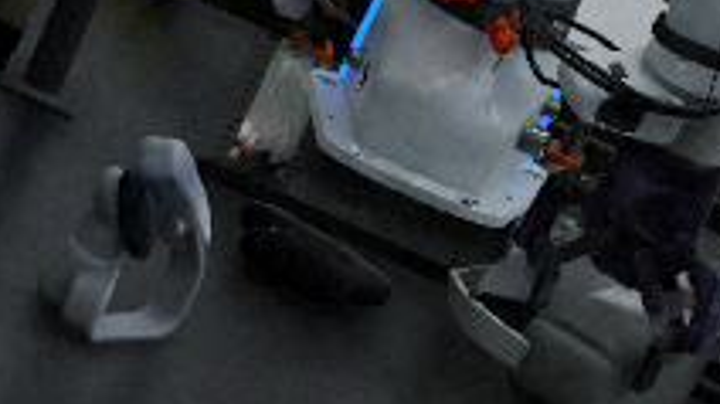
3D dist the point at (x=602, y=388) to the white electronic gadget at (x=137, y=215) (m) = 0.38
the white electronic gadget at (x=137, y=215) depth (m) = 4.24
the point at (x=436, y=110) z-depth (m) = 4.69
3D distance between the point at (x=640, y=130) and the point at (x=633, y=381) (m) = 0.18
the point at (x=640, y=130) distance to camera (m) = 4.38
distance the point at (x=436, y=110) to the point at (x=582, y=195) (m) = 0.25
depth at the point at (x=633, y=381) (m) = 4.46
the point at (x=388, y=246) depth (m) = 4.65
